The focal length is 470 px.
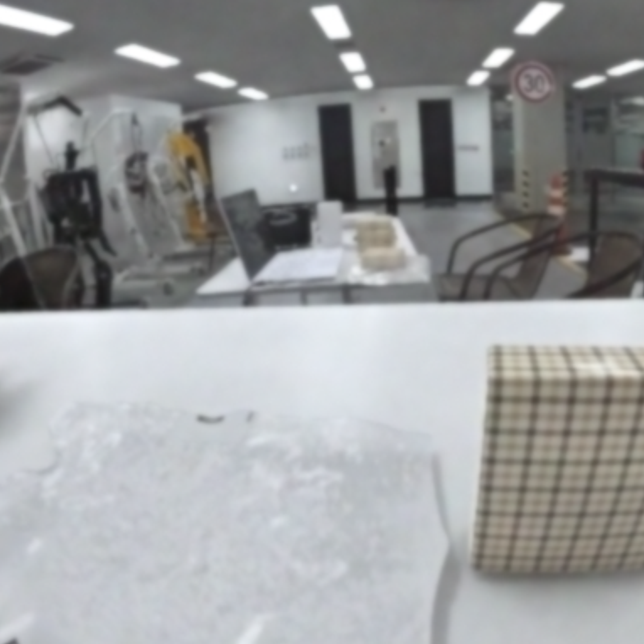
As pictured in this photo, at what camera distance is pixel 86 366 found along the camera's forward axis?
18.43 inches

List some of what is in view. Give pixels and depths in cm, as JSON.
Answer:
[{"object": "laptop", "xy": [238, 214], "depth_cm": 121.1}, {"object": "clear bubble wrap", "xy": [191, 557], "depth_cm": 19.0}, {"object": "beige plaid box", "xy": [626, 445], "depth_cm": 14.4}, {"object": "chair", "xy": [614, 263], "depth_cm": 131.1}]

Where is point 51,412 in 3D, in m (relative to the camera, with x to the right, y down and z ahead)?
(-0.246, 0.082, 0.369)

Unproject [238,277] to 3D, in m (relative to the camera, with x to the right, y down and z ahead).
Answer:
(-0.234, -0.124, 1.286)

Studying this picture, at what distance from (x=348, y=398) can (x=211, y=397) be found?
0.12 metres

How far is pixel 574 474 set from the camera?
154 mm

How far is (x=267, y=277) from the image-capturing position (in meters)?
1.19

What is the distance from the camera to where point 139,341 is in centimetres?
53.5

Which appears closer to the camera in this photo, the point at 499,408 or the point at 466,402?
the point at 499,408

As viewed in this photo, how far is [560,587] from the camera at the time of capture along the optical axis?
0.17 m

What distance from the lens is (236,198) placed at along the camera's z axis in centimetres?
123.3

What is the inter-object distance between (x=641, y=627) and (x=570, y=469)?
84 millimetres

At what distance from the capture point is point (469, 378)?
0.38 metres

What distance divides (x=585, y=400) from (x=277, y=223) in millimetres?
1526

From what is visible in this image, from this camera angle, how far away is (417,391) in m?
0.36

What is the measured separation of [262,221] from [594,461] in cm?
135.1

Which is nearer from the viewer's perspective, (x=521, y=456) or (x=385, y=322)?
(x=521, y=456)

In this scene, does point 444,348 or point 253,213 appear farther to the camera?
point 253,213
